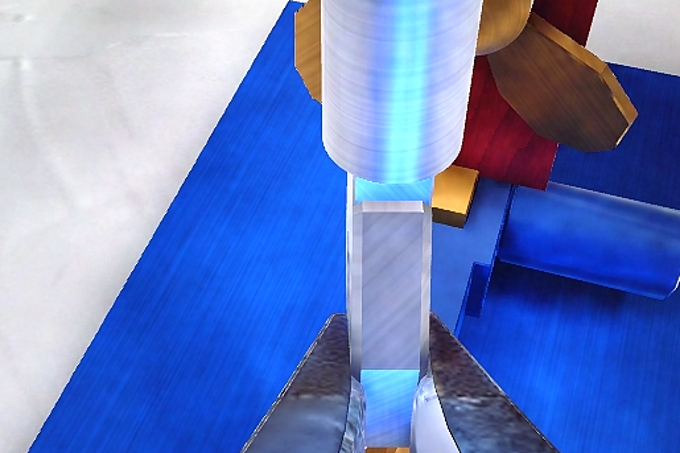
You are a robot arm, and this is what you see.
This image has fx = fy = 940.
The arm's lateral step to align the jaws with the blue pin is 41 mm to the right.
